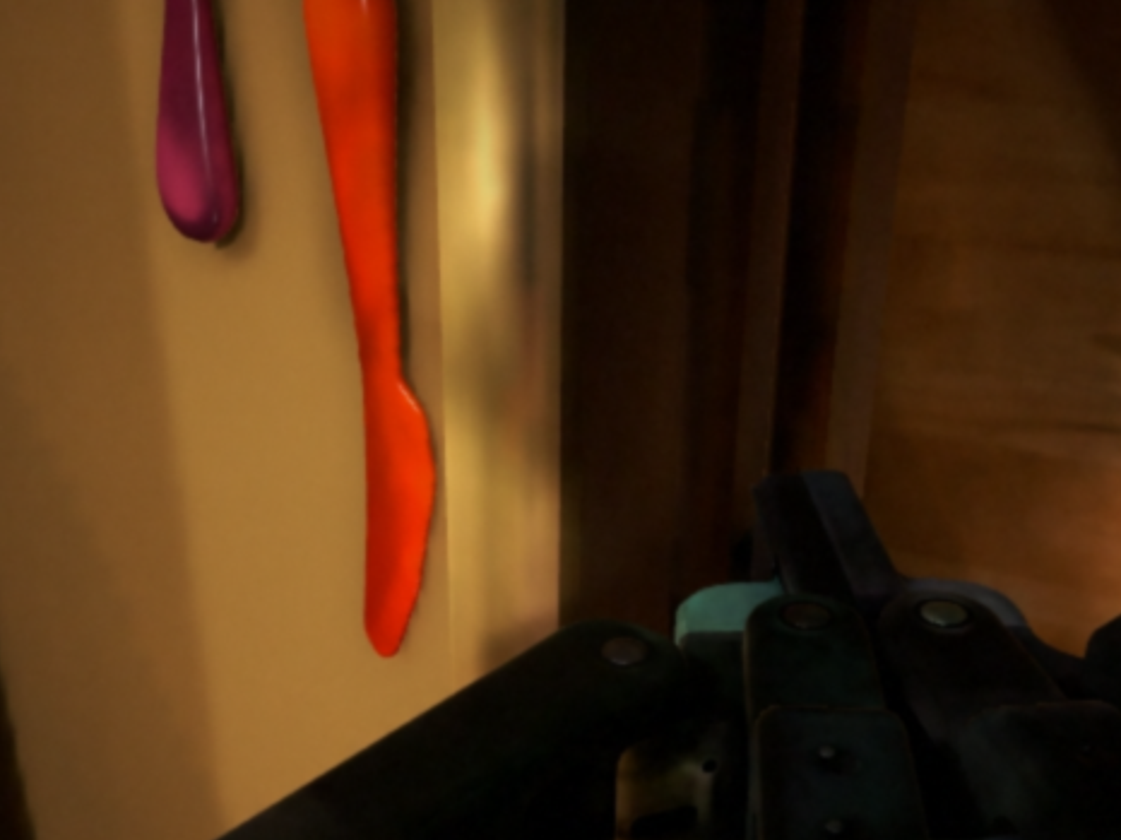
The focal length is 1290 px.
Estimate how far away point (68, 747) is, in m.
0.444
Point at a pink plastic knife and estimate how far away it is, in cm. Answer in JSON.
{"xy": [193, 200], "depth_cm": 31.0}
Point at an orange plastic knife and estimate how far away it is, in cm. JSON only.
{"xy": [393, 446], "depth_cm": 31.6}
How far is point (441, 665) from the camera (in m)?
0.339
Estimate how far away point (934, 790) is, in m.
0.128
